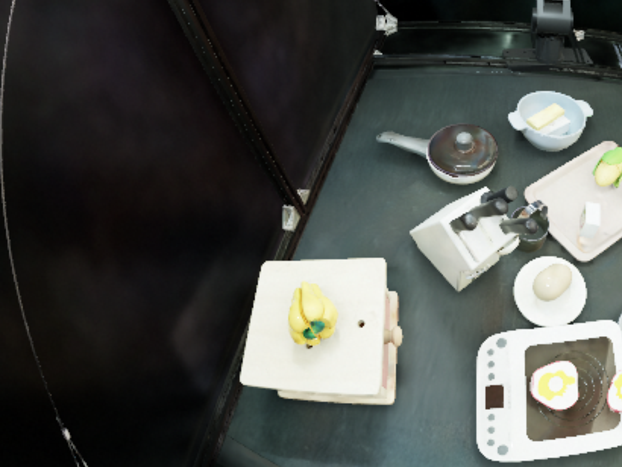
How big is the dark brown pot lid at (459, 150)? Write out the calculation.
Physical size ≈ 11.0 cm
Edges: (427, 150), (497, 150)
Size in pixels = 497 - 427 = 70 px
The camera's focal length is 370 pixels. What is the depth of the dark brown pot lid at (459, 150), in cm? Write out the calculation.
Depth = focal length · physical size / size in pixels = 370 · 11.0 / 70 = 58.1 cm
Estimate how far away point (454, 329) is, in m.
0.438
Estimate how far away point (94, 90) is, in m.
0.252
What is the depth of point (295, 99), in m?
0.569
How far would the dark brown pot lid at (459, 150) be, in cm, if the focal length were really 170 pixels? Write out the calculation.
Depth = focal length · physical size / size in pixels = 170 · 11.0 / 70 = 26.7 cm
